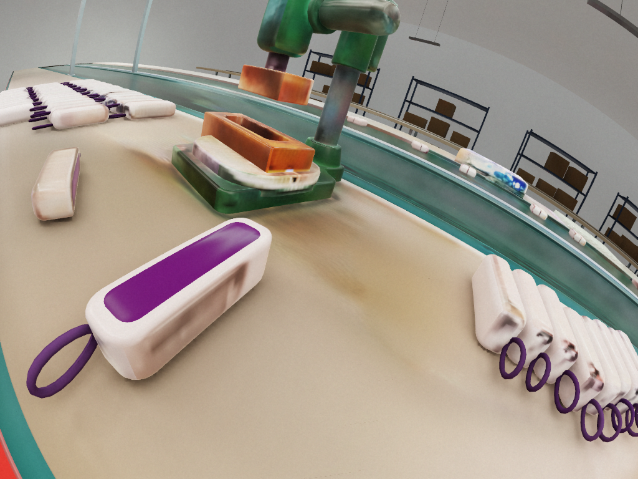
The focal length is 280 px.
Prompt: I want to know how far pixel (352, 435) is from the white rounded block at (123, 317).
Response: 10.5 centimetres

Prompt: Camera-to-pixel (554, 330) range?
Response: 16.0 centimetres

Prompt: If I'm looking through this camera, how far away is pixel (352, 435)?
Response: 10.4 centimetres

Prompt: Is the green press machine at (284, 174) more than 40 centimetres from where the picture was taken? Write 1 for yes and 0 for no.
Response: 0

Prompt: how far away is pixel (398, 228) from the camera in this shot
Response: 31.0 centimetres

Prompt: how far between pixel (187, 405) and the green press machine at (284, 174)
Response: 20.7 centimetres

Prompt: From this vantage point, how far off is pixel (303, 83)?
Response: 24.0 centimetres

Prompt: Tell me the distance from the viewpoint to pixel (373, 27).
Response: 18.9 centimetres

